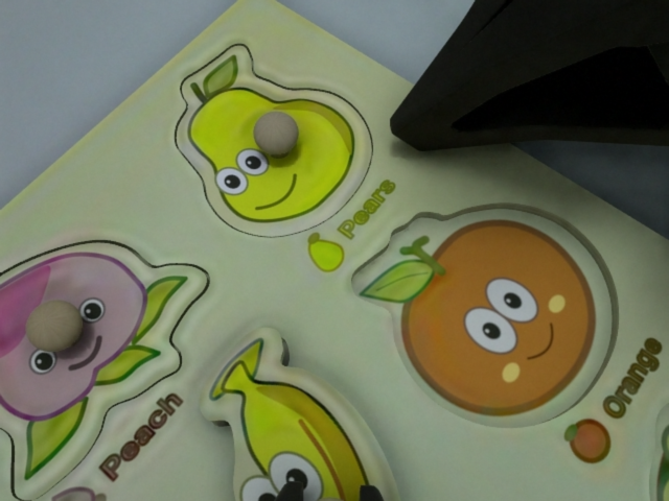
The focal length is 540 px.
Input: Say the depth of point 580,238.
Output: 142 millimetres
Input: Say the depth of point 260,219.
Output: 143 millimetres
Input: Say the depth of point 489,260.
Output: 142 millimetres
Input: Say the depth of point 225,411.
Output: 115 millimetres
Input: Say the depth of point 441,268.
Output: 141 millimetres
